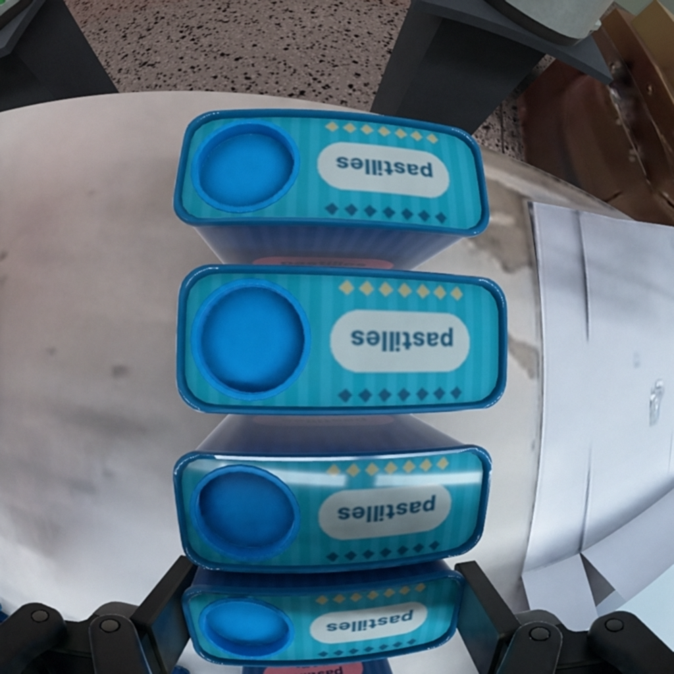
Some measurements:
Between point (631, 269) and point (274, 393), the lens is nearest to point (274, 393).
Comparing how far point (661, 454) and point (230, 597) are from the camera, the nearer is point (230, 597).
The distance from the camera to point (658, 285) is 20.6 cm.
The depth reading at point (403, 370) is 8.2 cm.
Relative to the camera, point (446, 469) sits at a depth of 8.4 cm.
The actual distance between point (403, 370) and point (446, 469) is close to 2.9 cm.
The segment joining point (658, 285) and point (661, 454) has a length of 14.8 cm.
